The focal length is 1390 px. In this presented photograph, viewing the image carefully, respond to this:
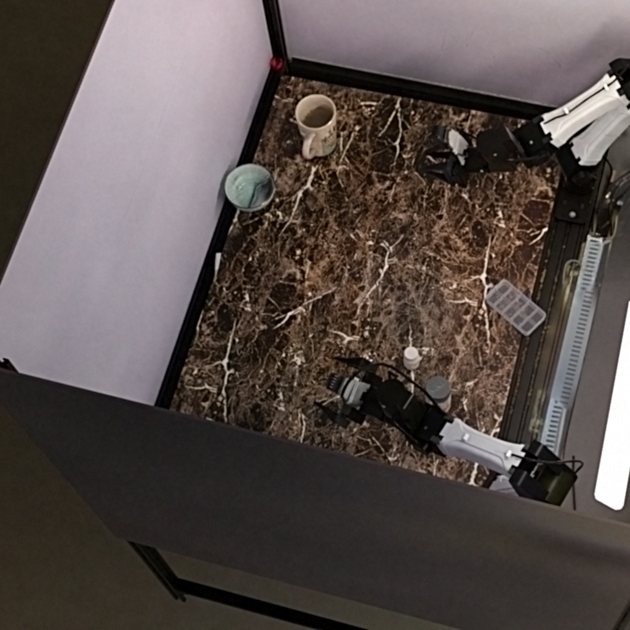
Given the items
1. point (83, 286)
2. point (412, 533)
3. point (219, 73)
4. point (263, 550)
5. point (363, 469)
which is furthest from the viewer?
point (219, 73)

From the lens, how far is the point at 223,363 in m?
3.077

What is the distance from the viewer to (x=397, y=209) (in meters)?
3.193

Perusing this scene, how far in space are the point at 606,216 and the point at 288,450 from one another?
1.388 m

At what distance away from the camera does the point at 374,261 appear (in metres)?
3.145

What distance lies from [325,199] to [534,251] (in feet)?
1.624

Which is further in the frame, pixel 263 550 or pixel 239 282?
pixel 239 282

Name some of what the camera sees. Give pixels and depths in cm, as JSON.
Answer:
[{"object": "beige mug", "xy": [312, 132], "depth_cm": 315.0}, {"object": "pale green bowl", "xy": [249, 187], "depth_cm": 323.4}, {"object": "clear pill organizer box", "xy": [507, 296], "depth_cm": 306.0}]

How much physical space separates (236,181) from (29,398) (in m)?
1.170

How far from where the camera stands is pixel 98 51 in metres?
2.309

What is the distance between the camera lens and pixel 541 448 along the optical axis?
2.492 meters

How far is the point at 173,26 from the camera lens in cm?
264.6

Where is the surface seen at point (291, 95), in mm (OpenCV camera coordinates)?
(-57, -527, 3339)

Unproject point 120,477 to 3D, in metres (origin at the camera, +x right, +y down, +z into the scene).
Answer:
(-0.348, 0.291, 2.495)

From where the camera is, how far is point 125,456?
233.9cm

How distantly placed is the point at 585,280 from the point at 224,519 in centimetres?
102.4

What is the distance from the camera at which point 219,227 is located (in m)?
3.240

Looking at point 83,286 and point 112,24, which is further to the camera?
point 83,286
